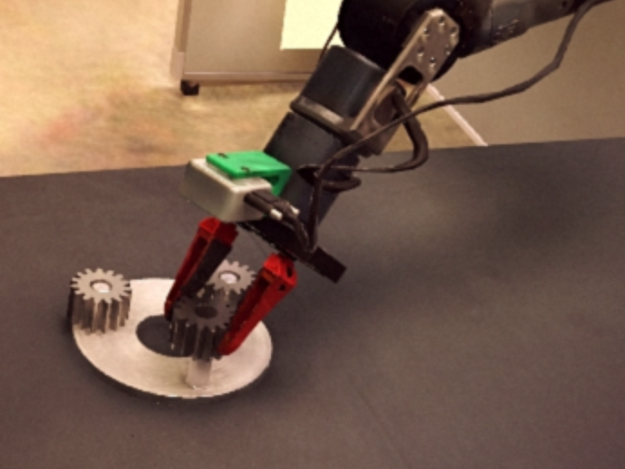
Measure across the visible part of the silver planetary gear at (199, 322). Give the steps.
True size ≈ 4.1 cm
Edges: (190, 355), (208, 295)
Apparent size = √((208 − 190)² + (355 − 295)²) = 63 px
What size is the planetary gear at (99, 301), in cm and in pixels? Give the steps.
True size ≈ 4.2 cm
Edges: (68, 297), (129, 305)
Apparent size = √((129 − 68)² + (305 − 297)²) = 62 px
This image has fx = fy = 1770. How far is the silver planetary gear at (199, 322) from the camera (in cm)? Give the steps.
Depth = focal length × true size ÷ apparent size = 1770 × 4.1 ÷ 63 = 115.2 cm
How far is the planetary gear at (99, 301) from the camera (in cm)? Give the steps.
Depth = focal length × true size ÷ apparent size = 1770 × 4.2 ÷ 62 = 119.9 cm
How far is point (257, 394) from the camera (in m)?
1.177
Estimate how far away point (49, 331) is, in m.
1.207
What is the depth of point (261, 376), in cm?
118.5
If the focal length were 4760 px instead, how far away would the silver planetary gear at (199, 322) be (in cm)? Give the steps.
Depth = focal length × true size ÷ apparent size = 4760 × 4.1 ÷ 63 = 309.8 cm
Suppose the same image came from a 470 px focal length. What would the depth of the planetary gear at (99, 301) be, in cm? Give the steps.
Depth = focal length × true size ÷ apparent size = 470 × 4.2 ÷ 62 = 31.8 cm
